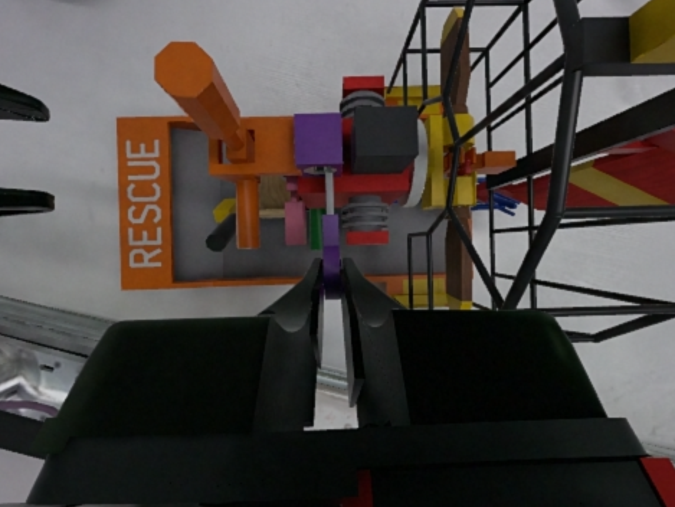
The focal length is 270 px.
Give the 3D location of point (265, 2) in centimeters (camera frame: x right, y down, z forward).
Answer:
(-8.8, -30.8, 32.1)

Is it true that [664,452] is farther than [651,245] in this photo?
Yes

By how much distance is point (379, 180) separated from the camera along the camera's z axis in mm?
160

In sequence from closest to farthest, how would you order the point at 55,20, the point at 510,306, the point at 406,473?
the point at 406,473
the point at 510,306
the point at 55,20

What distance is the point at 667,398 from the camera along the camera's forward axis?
352 millimetres

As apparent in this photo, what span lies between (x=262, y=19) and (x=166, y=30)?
118mm

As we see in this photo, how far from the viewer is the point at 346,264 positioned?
13.1cm

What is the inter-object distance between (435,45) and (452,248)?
0.964 feet

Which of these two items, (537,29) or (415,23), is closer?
(415,23)

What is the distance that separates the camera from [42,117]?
0.372 ft

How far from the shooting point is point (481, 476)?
0.086 ft

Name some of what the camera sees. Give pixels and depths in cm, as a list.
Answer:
- control stick (225,226): 22.0 cm
- key (328,258): 12.8 cm
- engine (302,149): 13.4 cm
- cage (671,35): 6.0 cm

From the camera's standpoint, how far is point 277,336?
0.121 ft

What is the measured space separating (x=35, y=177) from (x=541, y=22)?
64.9cm

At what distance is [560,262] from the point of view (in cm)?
34.3

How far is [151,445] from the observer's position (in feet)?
0.085

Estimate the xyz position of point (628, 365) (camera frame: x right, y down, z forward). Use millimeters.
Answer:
(360, 137, 349)

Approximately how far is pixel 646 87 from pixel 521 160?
33.0 centimetres
